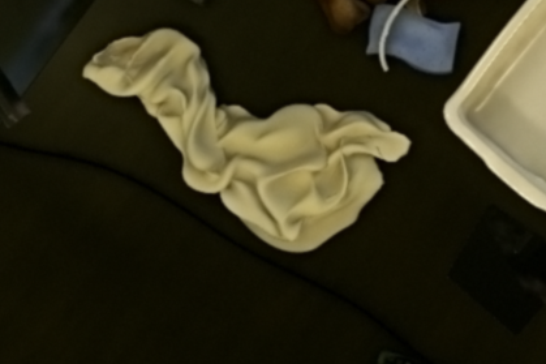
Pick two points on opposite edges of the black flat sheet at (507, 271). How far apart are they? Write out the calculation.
Physical span ≈ 11.3 cm
Edge pixels: (465, 243), (540, 293)
Apparent span = √((540 − 465)² + (293 − 243)²) = 90 px
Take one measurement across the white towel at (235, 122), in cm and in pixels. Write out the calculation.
Physical span ≈ 37.6 cm
Edge pixels: (114, 41), (362, 207)
Apparent span = √((362 − 114)² + (207 − 41)²) = 298 px
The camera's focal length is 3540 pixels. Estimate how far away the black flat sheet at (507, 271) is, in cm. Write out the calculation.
Distance = focal length × physical span ÷ apparent span = 3540 × 11.3 ÷ 90 = 444.5 cm
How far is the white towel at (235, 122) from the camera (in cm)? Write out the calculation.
Distance = focal length × physical span ÷ apparent span = 3540 × 37.6 ÷ 298 = 446.7 cm
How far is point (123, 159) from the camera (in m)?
4.439
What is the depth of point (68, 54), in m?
4.453
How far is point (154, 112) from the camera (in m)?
4.412
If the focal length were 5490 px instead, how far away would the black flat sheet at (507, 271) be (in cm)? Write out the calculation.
Distance = focal length × physical span ÷ apparent span = 5490 × 11.3 ÷ 90 = 689.3 cm
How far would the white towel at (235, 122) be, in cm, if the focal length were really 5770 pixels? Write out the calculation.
Distance = focal length × physical span ÷ apparent span = 5770 × 37.6 ÷ 298 = 728.0 cm
